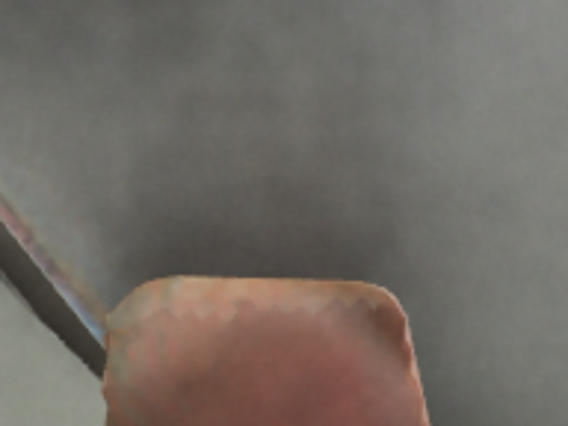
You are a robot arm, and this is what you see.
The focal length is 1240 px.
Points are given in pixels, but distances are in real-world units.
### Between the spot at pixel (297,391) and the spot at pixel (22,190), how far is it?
1.7 in

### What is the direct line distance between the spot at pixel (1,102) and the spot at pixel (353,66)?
1.4 in

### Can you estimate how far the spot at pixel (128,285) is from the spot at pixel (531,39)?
1.9 in

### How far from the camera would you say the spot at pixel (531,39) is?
4.9 in

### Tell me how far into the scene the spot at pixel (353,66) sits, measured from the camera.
4.9 in

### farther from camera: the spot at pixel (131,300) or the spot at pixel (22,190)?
The spot at pixel (22,190)

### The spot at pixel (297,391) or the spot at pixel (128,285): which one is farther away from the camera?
The spot at pixel (128,285)

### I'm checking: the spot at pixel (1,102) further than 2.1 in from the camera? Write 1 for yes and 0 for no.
1

